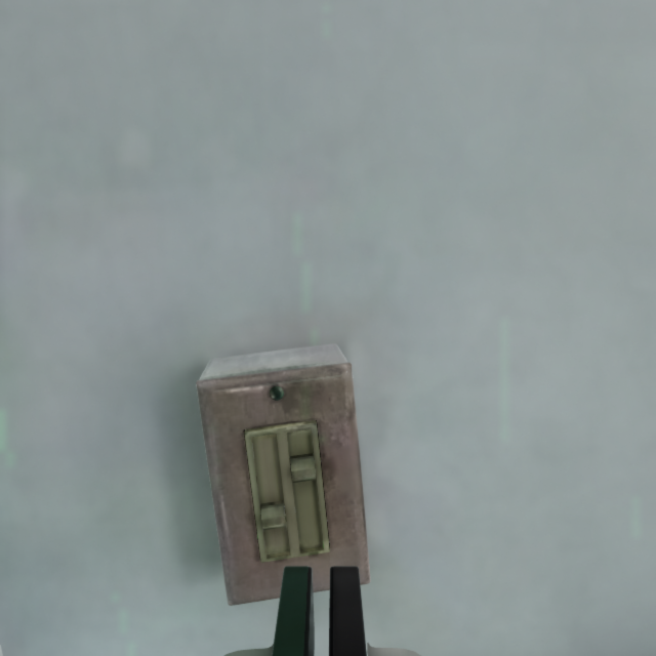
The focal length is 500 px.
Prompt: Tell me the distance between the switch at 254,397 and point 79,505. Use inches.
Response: 5.1 in.

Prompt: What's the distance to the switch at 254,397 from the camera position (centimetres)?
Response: 22.5 cm.

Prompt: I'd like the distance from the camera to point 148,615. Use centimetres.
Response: 28.7 cm.

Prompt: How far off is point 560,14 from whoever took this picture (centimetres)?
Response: 26.1 cm.

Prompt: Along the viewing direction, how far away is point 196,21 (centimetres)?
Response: 24.1 cm.

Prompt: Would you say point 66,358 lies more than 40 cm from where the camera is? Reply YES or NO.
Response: NO.

